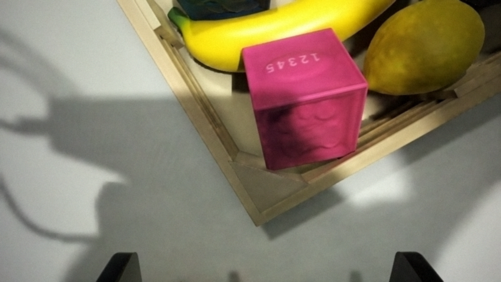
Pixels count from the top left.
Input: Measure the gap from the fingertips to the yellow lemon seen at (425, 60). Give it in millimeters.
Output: 125 millimeters.
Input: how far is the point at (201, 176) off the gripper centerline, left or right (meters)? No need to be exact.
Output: Left: 0.04 meters.
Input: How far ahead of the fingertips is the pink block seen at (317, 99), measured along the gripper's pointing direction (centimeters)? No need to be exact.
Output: 4 centimeters.
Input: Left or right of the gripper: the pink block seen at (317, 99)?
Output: Right.
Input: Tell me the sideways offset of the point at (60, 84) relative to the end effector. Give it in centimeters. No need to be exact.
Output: Left: 15 centimeters.
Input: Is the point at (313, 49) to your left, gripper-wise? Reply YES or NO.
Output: NO.
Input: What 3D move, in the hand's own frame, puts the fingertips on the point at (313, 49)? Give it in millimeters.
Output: Right: 29 millimeters, up: 70 millimeters, forward: 74 millimeters.
